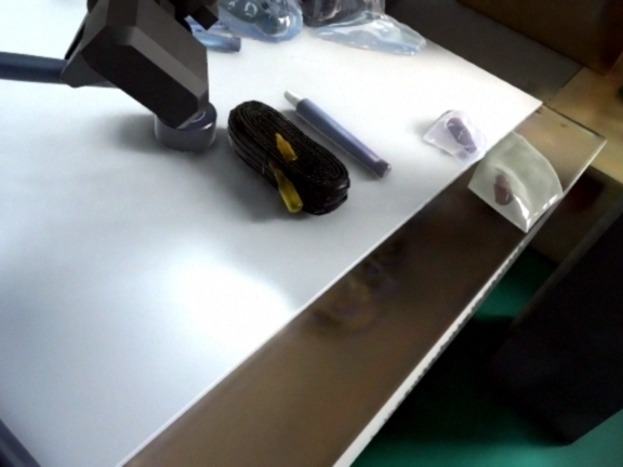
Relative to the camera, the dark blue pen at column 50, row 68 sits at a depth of 0.337 m.
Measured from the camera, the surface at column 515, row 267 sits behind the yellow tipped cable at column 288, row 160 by 0.522 m.
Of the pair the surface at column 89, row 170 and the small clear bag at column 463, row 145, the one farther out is the small clear bag at column 463, row 145.
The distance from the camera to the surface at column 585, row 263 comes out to 0.590 m.
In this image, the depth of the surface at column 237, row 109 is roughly 0.436 m.
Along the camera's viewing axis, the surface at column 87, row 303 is 0.333 m out.
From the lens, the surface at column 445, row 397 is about 0.741 m away.
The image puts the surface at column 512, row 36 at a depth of 1.085 m.
